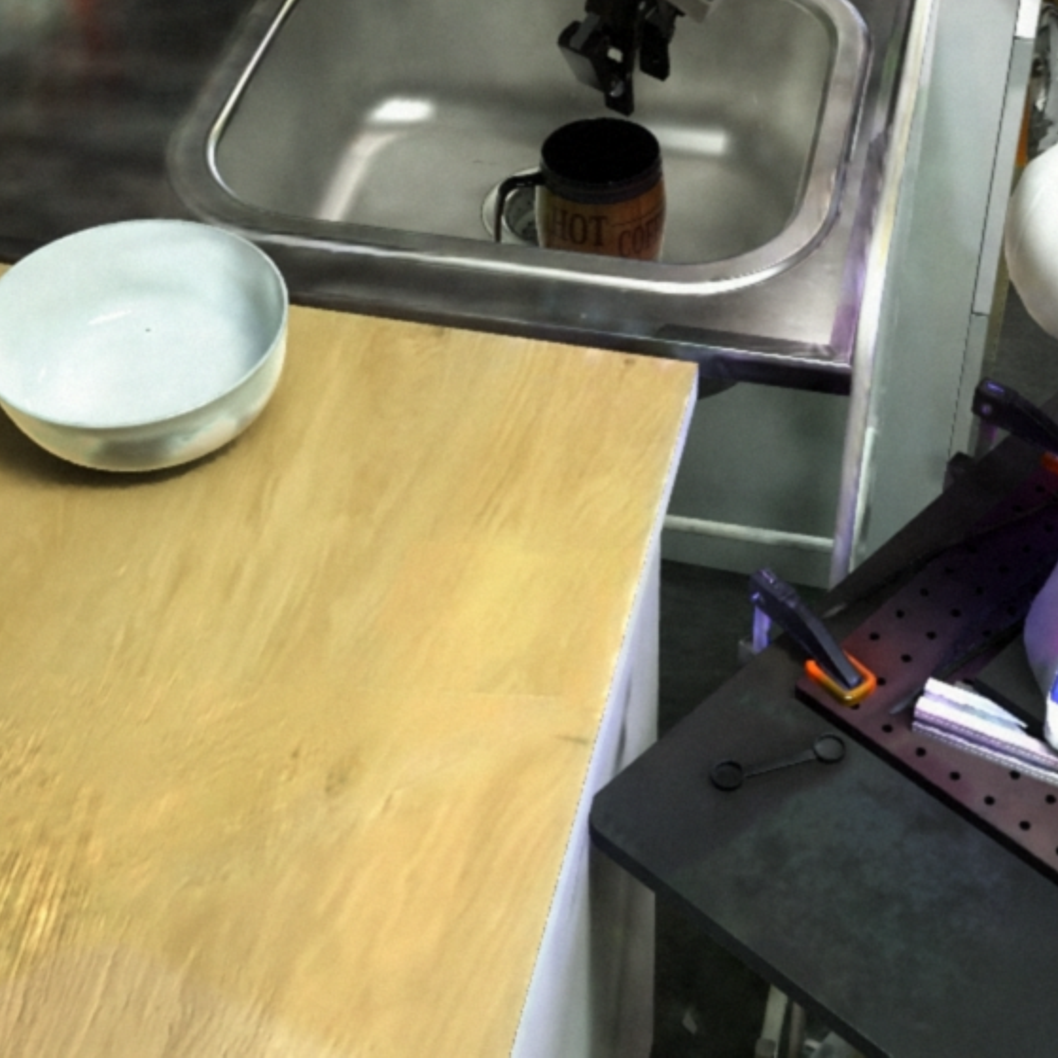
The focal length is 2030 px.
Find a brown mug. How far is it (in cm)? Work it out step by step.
Position in the image: (621, 212)
Edge pixels: (520, 175), (665, 193)
Size in pixels = sqrt((665 - 520)^2 + (193 - 175)^2) = 146 px
Physical size: about 10.6 cm
Depth = focal length * physical size / size in pixels = 2030 * 10.6 / 146 = 147.4 cm
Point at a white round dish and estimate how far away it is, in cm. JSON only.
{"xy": [110, 322], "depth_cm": 123.3}
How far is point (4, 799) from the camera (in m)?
1.002
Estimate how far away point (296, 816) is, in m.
0.996
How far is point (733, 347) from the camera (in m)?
1.248
